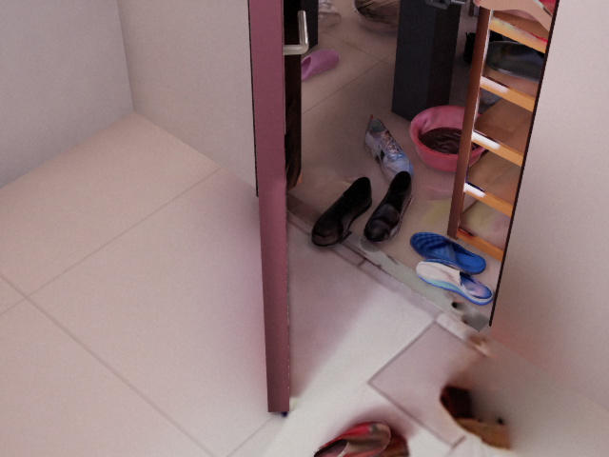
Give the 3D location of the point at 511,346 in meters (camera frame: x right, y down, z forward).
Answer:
(0.558, 0.317, 2.619)

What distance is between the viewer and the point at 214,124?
3.07 meters

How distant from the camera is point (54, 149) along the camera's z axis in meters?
3.19

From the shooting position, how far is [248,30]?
105.92 inches

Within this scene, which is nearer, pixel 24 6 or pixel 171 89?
pixel 24 6

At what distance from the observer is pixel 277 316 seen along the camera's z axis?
220.4cm

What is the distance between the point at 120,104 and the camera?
332.4 cm

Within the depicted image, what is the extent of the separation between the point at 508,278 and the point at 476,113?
0.46m

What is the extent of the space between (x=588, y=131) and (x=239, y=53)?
1107mm

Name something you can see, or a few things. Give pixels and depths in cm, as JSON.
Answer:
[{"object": "black shoe", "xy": [348, 204], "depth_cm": 293.6}, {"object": "sneaker", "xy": [389, 151], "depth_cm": 310.8}, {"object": "blue white slipper", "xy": [443, 273], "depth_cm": 277.1}, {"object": "pink door", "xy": [273, 158], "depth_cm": 187.7}]

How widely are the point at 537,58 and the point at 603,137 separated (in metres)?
0.50

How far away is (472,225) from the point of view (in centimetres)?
292.5

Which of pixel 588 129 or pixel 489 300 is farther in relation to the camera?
pixel 489 300

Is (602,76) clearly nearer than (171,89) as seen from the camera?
Yes

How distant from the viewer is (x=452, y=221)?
289.4 centimetres

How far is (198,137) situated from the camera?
10.432 feet

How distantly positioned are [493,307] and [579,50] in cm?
87.8

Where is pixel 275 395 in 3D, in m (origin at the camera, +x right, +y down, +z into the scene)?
(-0.072, 0.416, 2.414)
